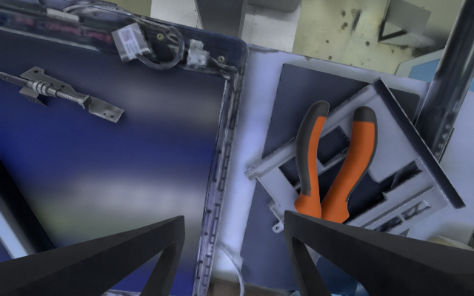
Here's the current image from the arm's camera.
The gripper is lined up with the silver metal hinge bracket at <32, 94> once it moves six inches to the left and three inches up.
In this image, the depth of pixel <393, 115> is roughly six inches.
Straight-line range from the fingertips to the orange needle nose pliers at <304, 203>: three inches.
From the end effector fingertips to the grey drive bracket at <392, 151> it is six inches.
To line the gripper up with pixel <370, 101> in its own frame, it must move three inches up.
